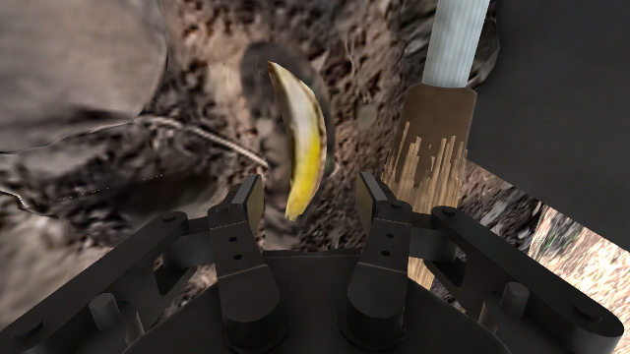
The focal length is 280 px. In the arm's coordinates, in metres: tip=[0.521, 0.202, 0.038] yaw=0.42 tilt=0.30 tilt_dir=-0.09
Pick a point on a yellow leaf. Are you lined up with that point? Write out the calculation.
Yellow leaf: at (310, 135)
Where the gripper would land: (293, 159)
Gap right in the picture ≈ 0.014 m
Gap up in the picture ≈ 0.014 m
Picture right, in the arm's axes = (cos(yaw), sin(yaw)) = (cos(0.42), sin(0.42)) = (0.913, 0.408)
Picture up, in the arm's axes = (-sin(yaw), cos(yaw)) = (-0.408, 0.913)
Move = gap right * picture right + gap up * picture up = 0.014 * (0.913, 0.408) + 0.014 * (-0.408, 0.913) = (0.007, 0.018) m
Goal = tip + move = (0.521, 0.202) + (0.007, 0.018) = (0.528, 0.220) m
Distance to move = sqrt(0.007^2 + 0.018^2) = 0.019 m
Lined up (within 0.02 m)? 0.019 < 0.02, so yes
